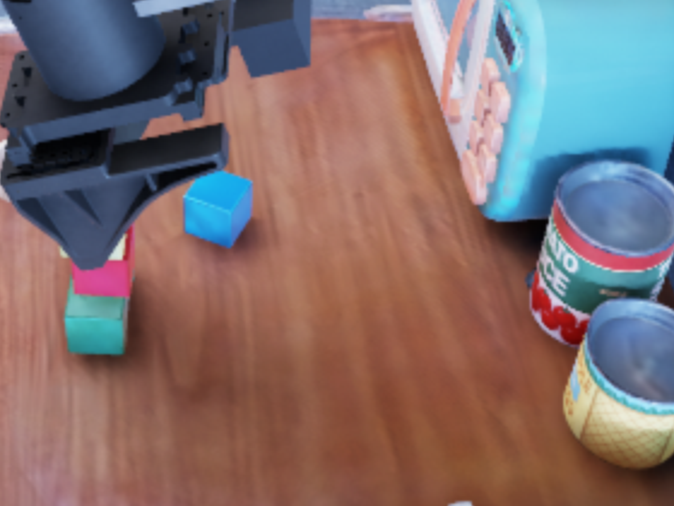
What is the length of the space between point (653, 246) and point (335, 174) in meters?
0.207

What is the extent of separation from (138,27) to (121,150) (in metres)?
0.055

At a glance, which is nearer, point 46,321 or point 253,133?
point 46,321

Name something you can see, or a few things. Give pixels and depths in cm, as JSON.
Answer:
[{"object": "green arch block", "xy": [97, 333], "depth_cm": 69.7}, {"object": "tomato sauce can", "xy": [600, 254], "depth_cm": 68.4}, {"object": "blue cube", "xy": [225, 201], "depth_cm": 75.2}]

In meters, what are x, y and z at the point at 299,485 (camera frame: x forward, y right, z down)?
(0.667, -0.018, 0.115)

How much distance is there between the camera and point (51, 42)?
0.557m

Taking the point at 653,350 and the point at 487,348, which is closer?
the point at 653,350

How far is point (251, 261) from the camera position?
0.764 metres

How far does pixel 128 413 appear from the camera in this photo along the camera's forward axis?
2.257 feet

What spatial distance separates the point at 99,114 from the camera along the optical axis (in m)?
0.575

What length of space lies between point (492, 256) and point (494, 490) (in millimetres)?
158

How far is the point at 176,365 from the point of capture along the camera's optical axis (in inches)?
27.98

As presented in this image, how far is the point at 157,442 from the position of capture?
26.67 inches

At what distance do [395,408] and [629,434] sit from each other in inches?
4.68

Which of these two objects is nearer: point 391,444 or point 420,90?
point 391,444

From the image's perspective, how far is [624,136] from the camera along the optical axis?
72.9 centimetres

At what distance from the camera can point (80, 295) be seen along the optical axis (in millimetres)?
698

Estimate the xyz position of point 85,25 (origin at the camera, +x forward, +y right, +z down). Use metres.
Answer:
(0.552, -0.103, -0.093)
